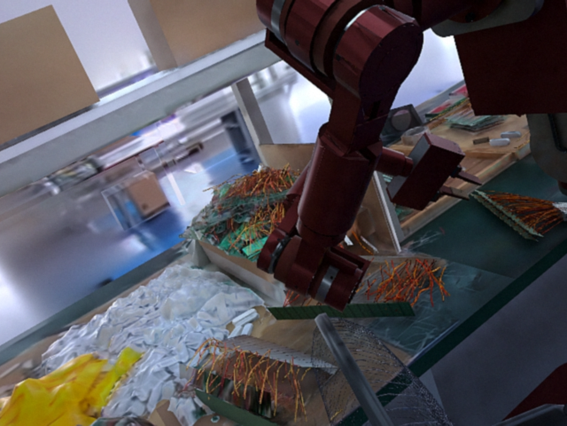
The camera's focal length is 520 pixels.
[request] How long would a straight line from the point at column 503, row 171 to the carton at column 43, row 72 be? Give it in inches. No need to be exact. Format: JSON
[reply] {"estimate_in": 42}
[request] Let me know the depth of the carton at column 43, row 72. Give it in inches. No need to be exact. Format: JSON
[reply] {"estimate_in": 34}
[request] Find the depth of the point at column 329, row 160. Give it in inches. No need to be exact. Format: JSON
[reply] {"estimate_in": 22}
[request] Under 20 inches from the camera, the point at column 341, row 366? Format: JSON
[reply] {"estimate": true}
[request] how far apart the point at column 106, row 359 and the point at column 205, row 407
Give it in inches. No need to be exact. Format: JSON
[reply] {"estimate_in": 14}
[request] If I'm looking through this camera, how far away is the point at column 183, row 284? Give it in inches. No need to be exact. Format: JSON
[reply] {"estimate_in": 50}
